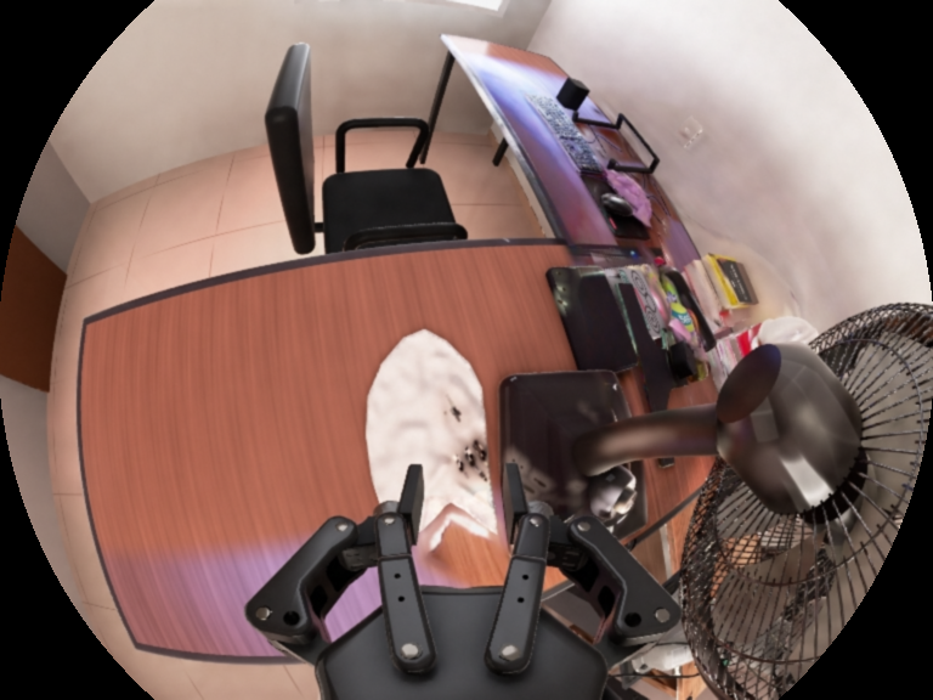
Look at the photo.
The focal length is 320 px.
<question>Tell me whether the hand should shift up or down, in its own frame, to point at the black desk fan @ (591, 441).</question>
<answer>down</answer>
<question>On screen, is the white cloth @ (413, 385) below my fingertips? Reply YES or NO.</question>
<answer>NO</answer>
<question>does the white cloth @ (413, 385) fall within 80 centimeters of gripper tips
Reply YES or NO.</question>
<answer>YES</answer>
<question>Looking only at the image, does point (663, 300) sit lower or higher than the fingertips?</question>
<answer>higher</answer>
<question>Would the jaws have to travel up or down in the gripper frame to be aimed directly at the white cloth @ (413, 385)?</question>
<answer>down</answer>
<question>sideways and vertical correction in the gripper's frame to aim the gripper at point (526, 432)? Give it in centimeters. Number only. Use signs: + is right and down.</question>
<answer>9.8, 16.1</answer>
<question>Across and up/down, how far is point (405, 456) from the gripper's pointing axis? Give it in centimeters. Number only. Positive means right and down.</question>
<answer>-9.2, 18.3</answer>
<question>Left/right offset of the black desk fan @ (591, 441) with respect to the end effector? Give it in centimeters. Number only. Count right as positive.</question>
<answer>17.9</answer>
